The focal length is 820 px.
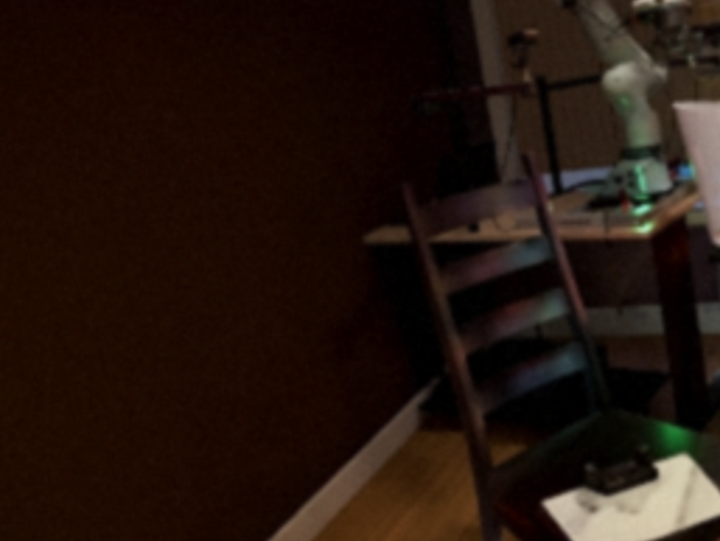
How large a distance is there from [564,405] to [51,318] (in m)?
1.604

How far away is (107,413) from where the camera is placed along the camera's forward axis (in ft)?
6.305

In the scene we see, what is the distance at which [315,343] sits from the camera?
256.9cm

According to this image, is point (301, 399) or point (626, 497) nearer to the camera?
point (626, 497)

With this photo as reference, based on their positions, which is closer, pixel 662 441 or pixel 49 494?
pixel 662 441

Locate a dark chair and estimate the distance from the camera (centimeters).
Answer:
(561, 461), 166.5 centimeters

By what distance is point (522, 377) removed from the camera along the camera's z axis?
1.767m

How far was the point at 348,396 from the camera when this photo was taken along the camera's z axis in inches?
106.76

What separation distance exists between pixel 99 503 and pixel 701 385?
168.5 centimetres

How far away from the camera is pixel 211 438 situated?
2187 millimetres

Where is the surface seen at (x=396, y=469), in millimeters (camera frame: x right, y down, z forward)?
(129, 646, 2805)

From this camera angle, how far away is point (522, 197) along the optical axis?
5.863ft

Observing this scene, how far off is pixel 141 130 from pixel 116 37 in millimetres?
220

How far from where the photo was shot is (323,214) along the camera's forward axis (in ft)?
8.632

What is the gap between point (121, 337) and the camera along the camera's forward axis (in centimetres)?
195.6

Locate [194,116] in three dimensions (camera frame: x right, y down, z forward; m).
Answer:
(-0.419, -0.399, 2.163)

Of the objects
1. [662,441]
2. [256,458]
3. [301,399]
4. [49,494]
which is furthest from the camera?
[301,399]

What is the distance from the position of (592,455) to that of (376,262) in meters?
1.361
